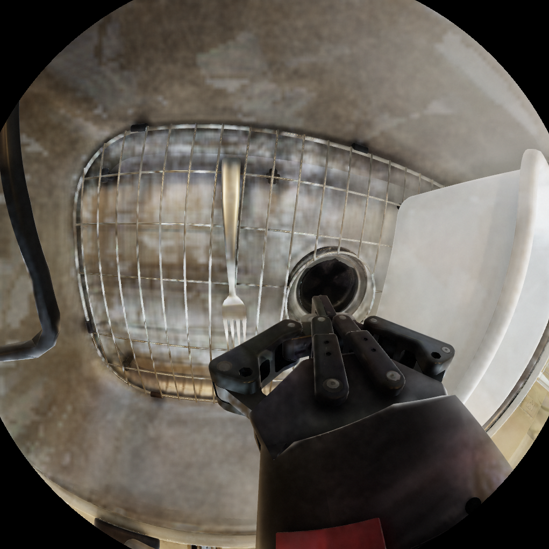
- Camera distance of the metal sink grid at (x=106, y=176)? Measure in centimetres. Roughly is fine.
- 16 centimetres, roughly.
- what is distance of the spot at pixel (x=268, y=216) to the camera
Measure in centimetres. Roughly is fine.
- About 20 centimetres.
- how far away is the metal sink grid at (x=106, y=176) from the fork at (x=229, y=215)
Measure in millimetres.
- 151 millimetres
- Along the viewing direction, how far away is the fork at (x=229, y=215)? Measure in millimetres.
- It's roughly 186 millimetres from the lens.
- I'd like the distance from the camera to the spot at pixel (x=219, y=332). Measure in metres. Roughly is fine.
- Close to 0.27 metres.
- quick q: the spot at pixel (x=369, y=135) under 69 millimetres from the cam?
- Nope.
